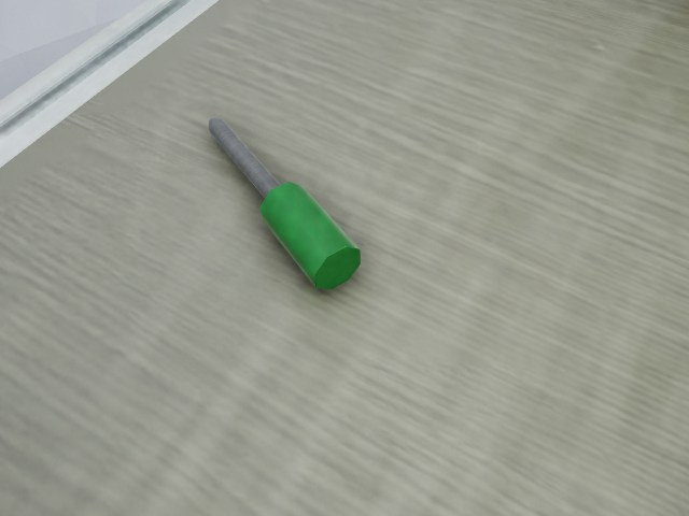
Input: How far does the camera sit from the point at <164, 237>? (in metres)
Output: Around 0.162 meters
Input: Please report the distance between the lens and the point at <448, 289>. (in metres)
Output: Around 0.152 meters
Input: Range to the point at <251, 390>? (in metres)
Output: Around 0.135 meters
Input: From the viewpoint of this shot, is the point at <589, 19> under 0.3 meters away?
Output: Yes
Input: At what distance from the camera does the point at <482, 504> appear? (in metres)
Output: Around 0.120 meters
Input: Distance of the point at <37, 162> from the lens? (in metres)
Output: Around 0.179 meters
